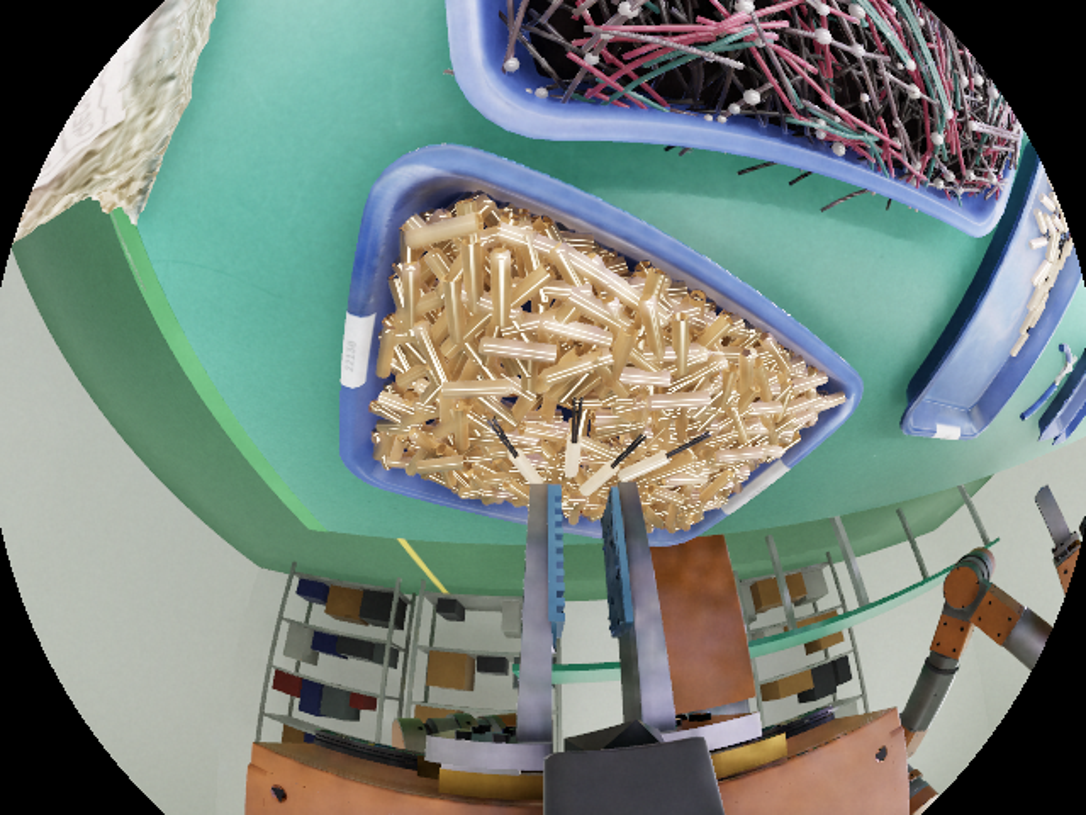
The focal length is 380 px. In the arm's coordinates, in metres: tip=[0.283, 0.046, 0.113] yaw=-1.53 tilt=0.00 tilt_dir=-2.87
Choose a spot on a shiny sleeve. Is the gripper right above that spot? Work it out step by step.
Shiny sleeve: pixel (677, 398)
Where the gripper would land: (575, 428)
Error right in the image ≈ 0.035 m
Error up in the image ≈ 0.017 m
Image right, in the arm's axes = (cos(yaw), sin(yaw)) = (cos(-1.53), sin(-1.53)) = (0.041, -0.999)
Image up, in the arm's axes = (-sin(yaw), cos(yaw)) = (0.999, 0.041)
Move = error right × image right + error up × image up = 0.035 × (0.041, -0.999) + 0.017 × (0.999, 0.041) = (0.018, -0.034) m
New position = tip + move = (0.283, 0.046) + (0.018, -0.034) = (0.301, 0.012) m
Distance to move = √(0.018² + (-0.034)²) = 0.038 m
Lined up (within 0.02 m)? 0.038 ≥ 0.02, so no
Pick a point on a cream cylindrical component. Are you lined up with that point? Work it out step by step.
Cream cylindrical component: pixel (570, 460)
Where the gripper would land: (575, 428)
Error right in the image ≈ -0.001 m
Error up in the image ≈ -0.017 m
Image right, in the arm's axes = (cos(yaw), sin(yaw)) = (cos(-1.53), sin(-1.53)) = (0.041, -0.999)
Image up, in the arm's axes = (-sin(yaw), cos(yaw)) = (0.999, 0.041)
Move = error right × image right + error up × image up = -0.001 × (0.041, -0.999) + (-0.017) × (0.999, 0.041) = (-0.017, 0.000) m
New position = tip + move = (0.283, 0.046) + (-0.017, 0.000) = (0.266, 0.046) m
Distance to move = √((-0.017)² + 0.000²) = 0.017 m
Lined up (within 0.02 m)? 0.017 < 0.02, so yes
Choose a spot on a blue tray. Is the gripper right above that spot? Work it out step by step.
Blue tray: pixel (969, 357)
Where the gripper would land: (575, 428)
Error right in the image ≈ 0.273 m
Error up in the image ≈ 0.031 m
Image right, in the arm's axes = (cos(yaw), sin(yaw)) = (cos(-1.53), sin(-1.53)) = (0.041, -0.999)
Image up, in the arm's axes = (-sin(yaw), cos(yaw)) = (0.999, 0.041)
Move = error right × image right + error up × image up = 0.273 × (0.041, -0.999) + 0.031 × (0.999, 0.041) = (0.042, -0.271) m
New position = tip + move = (0.283, 0.046) + (0.042, -0.271) = (0.325, -0.225) m
Distance to move = √(0.042² + (-0.271)²) = 0.274 m
Lined up (within 0.02 m)? 0.274 ≥ 0.02, so no
